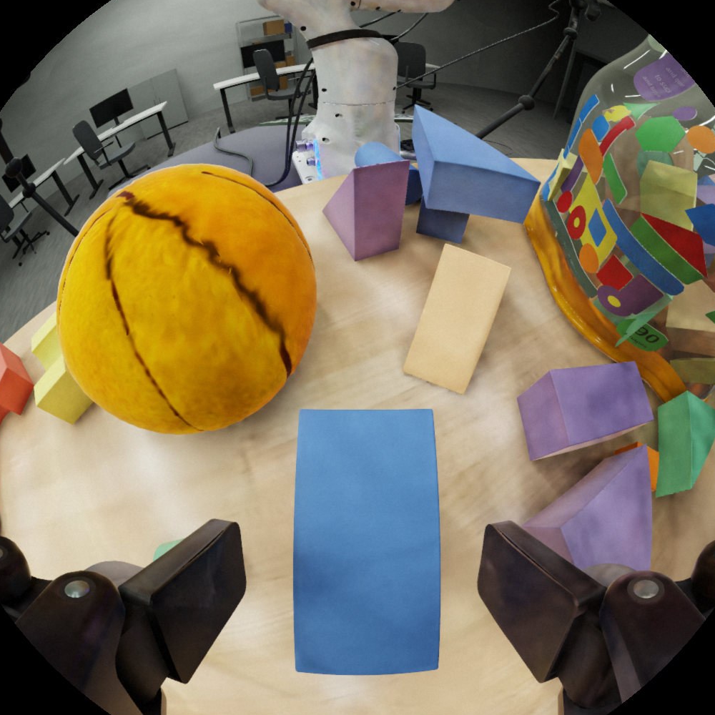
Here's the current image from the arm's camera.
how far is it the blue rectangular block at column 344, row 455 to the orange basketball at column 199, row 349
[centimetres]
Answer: It comes to 5.6cm.
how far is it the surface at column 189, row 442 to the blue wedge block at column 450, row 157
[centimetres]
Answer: It comes to 22.9cm.
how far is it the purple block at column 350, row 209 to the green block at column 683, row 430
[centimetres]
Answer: It comes to 27.5cm.
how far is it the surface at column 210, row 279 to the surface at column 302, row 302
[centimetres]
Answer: It comes to 4.3cm.
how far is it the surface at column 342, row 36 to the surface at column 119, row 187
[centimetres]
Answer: It comes to 76.2cm.
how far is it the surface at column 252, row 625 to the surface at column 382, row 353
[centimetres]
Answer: It comes to 16.7cm.
